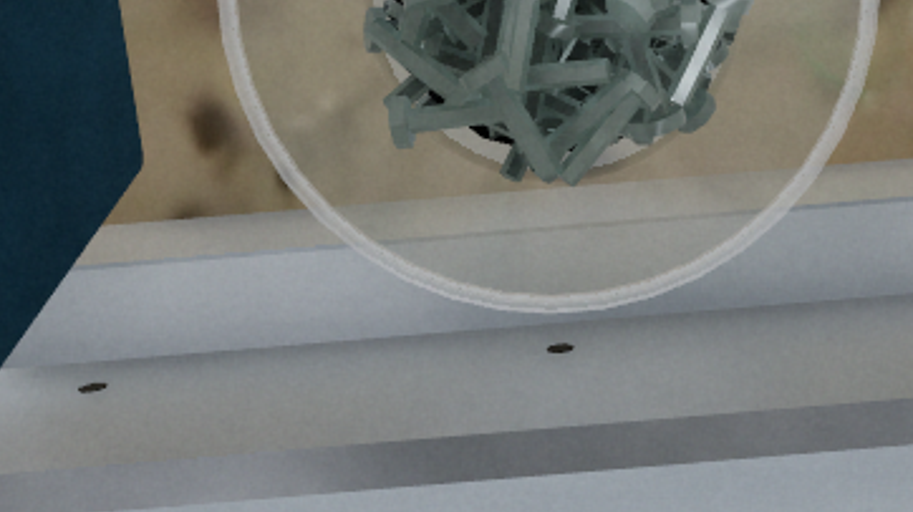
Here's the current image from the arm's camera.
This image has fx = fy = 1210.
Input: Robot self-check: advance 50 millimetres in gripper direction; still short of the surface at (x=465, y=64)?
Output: No.
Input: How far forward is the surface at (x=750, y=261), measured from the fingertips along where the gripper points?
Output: About 19 millimetres.
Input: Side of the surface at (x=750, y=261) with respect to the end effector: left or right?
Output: Right.
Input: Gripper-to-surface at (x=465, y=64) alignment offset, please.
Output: Left: 11 millimetres, then down: 15 millimetres.
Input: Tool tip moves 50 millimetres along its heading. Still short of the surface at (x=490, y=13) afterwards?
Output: No.
